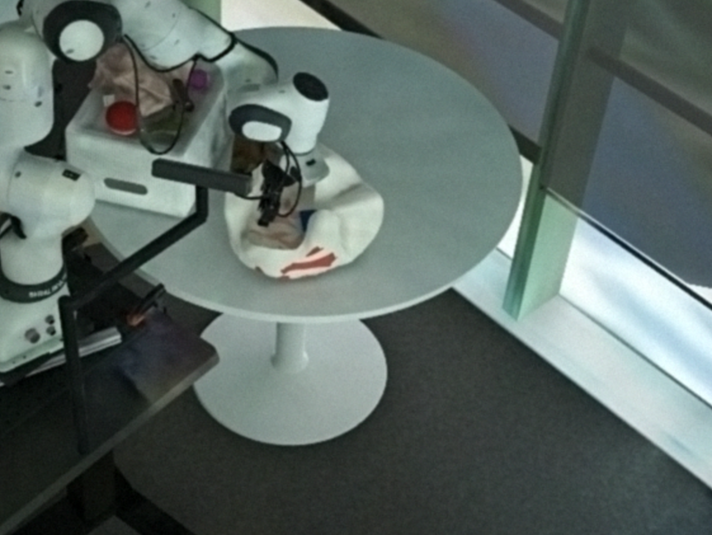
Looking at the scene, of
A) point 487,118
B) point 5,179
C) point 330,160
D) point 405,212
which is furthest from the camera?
point 487,118

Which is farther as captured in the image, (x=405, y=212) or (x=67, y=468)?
(x=405, y=212)

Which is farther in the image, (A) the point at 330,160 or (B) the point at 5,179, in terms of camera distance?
(A) the point at 330,160

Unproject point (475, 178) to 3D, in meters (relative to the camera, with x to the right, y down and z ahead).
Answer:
(0.271, -0.202, 3.022)

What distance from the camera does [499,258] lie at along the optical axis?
3.888 metres

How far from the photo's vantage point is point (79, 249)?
9.078 feet

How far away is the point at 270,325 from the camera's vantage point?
11.913 feet

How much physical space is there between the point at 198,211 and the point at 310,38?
117.3cm

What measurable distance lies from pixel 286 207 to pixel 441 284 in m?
0.388

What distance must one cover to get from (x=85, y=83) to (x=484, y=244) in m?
1.739

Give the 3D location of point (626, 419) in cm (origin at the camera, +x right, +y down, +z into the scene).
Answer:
(71.0, 40.0, 348.4)

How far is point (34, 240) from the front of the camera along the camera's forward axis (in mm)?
2331

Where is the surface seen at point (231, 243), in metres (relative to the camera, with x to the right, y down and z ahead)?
(-0.254, -0.049, 2.730)

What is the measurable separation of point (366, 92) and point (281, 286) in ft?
2.288

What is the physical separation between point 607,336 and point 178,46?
6.130 ft

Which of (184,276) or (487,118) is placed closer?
(184,276)

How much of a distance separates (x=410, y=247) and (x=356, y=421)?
29.00 inches

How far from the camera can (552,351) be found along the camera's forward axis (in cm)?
364.1

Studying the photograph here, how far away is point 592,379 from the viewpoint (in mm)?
3578

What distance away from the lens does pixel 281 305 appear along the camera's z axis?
269.4 cm

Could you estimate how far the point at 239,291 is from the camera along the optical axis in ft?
8.903

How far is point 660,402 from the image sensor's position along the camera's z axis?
3.535 metres

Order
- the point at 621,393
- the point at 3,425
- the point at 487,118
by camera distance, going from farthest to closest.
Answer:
the point at 621,393, the point at 487,118, the point at 3,425
